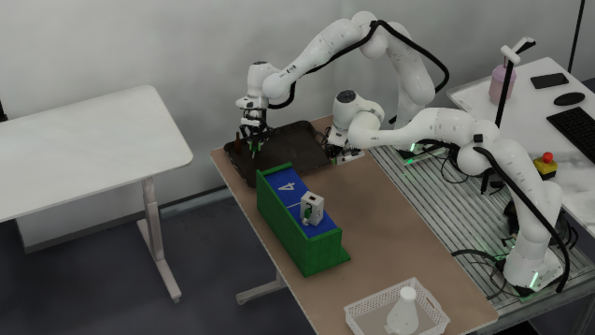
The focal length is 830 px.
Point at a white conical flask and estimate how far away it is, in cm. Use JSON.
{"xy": [408, 322], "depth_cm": 272.0}
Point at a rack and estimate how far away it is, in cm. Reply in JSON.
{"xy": [318, 247], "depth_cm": 285.3}
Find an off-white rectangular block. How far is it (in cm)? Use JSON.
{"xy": [307, 201], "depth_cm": 282.5}
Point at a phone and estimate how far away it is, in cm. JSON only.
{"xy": [543, 83], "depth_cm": 382.4}
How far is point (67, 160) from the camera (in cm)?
335.7
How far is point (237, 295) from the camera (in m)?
3.93
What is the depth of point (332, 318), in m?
2.81
